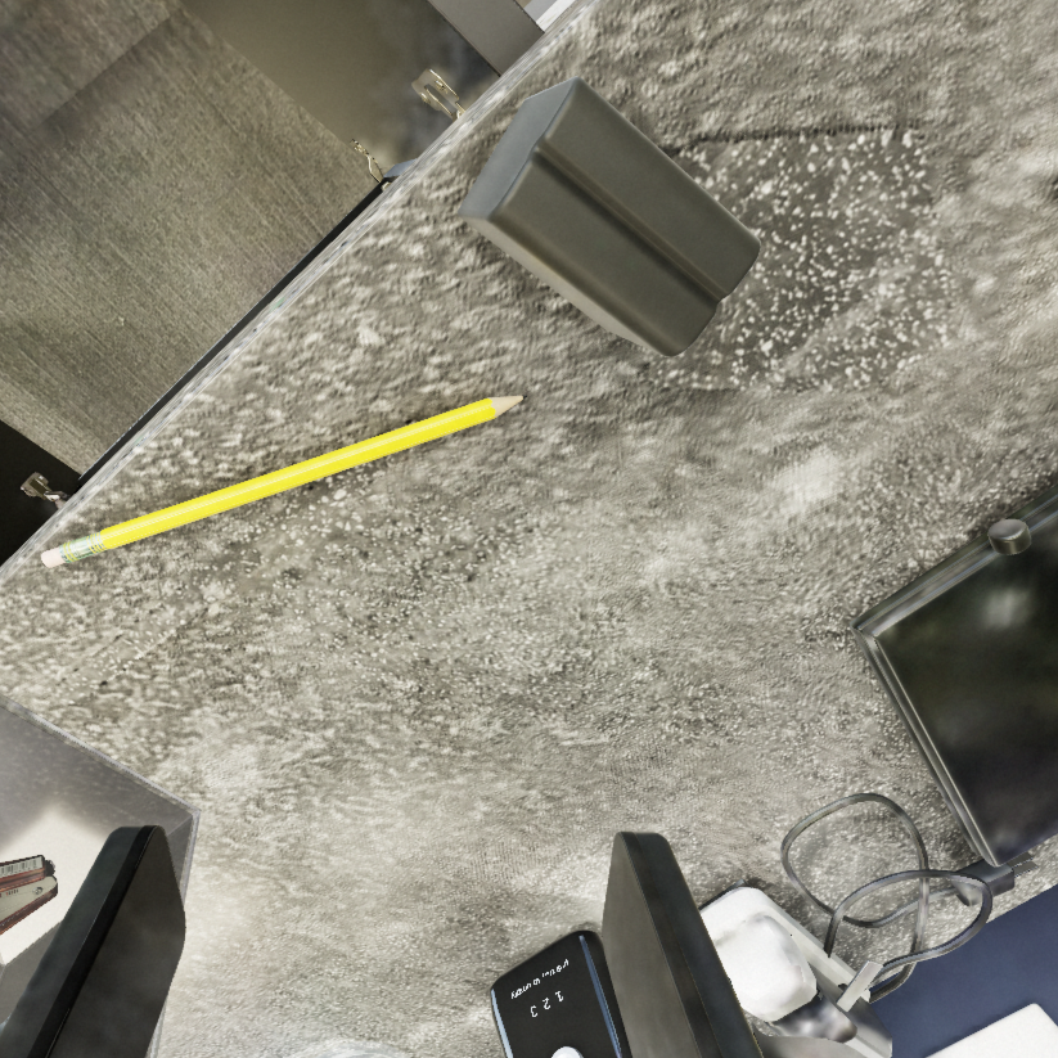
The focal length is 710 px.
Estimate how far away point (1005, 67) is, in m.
0.235
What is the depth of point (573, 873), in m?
0.405
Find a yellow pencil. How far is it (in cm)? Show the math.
Position in the image: (178, 511)
Edges: (42, 561), (527, 396)
Apparent size = √((527 − 42)² + (561 − 396)²) = 512 px
True size ≈ 18.8 cm
Depth = focal length × true size ÷ apparent size = 710 × 18.8 ÷ 512 = 26.1 cm
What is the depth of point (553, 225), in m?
0.184
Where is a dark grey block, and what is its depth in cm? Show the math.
Position in the image: (657, 260)
Edges: (504, 134), (721, 301)
Apparent size = √((721 − 504)² + (301 − 134)²) = 274 px
True size ≈ 8.0 cm
Depth = focal length × true size ÷ apparent size = 710 × 8.0 ÷ 274 = 20.7 cm
